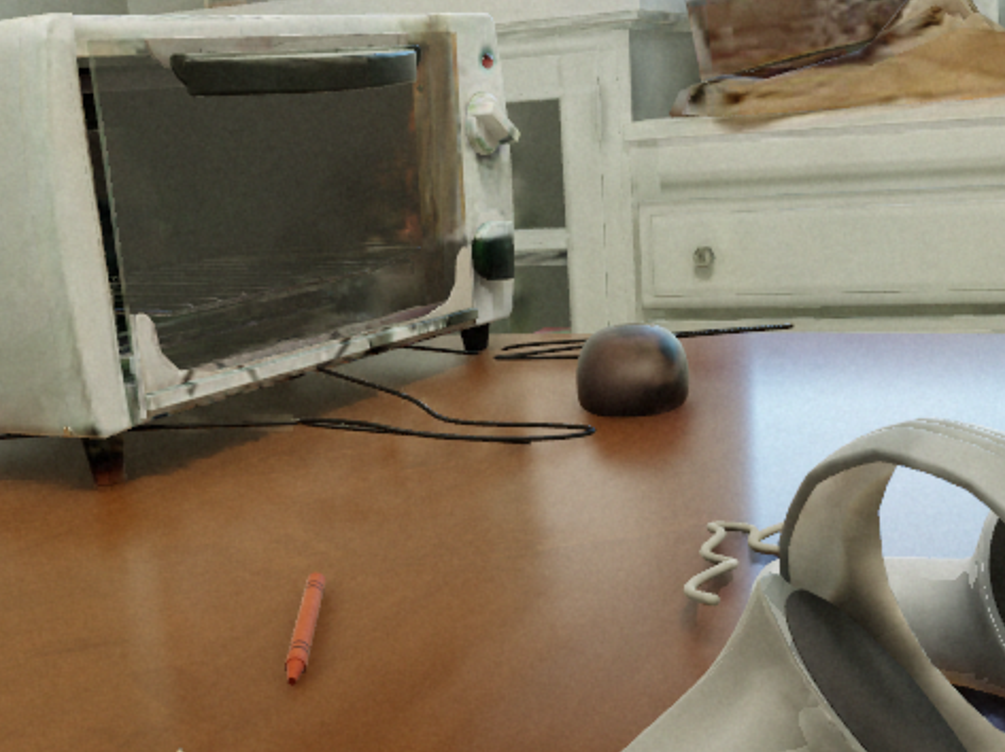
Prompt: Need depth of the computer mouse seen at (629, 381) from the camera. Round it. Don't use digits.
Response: Sixty-nine centimetres.

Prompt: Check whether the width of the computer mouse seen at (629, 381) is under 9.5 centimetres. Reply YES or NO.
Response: YES.

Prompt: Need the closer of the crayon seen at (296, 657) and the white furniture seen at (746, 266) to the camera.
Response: The crayon.

